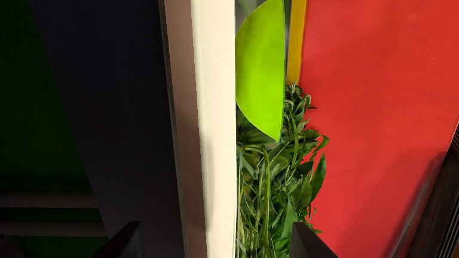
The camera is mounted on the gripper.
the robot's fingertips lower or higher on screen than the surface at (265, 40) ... Lower
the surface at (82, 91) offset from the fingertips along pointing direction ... 1.3 inches
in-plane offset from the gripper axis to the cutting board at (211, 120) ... 0.1 inches left; 1.2 inches up
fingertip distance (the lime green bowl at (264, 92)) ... 12.9 inches
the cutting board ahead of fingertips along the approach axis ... 0.5 inches
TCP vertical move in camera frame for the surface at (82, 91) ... Up
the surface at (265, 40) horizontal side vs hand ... Right
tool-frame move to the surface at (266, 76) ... 1.7 inches right; 3.1 inches down; 12.3 inches forward
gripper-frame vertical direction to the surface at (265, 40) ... Down
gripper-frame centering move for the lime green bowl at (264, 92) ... 1.7 inches right; 3.7 inches down
